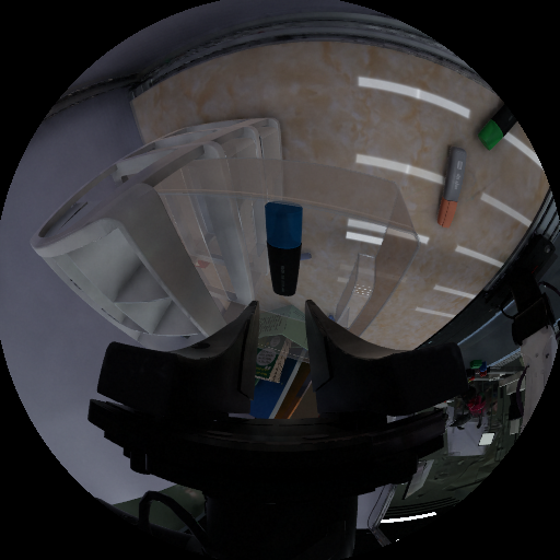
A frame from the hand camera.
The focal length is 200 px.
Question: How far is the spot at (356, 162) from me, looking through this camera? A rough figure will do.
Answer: approximately 0.21 m

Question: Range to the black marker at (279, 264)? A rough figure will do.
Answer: approximately 0.16 m

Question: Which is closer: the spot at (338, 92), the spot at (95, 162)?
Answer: the spot at (338, 92)

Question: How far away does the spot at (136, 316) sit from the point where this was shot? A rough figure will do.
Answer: approximately 0.14 m

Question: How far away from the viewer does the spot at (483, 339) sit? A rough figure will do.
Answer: approximately 0.35 m

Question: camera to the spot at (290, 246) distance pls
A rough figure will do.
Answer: approximately 0.14 m

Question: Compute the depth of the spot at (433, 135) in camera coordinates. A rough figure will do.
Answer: approximately 0.13 m

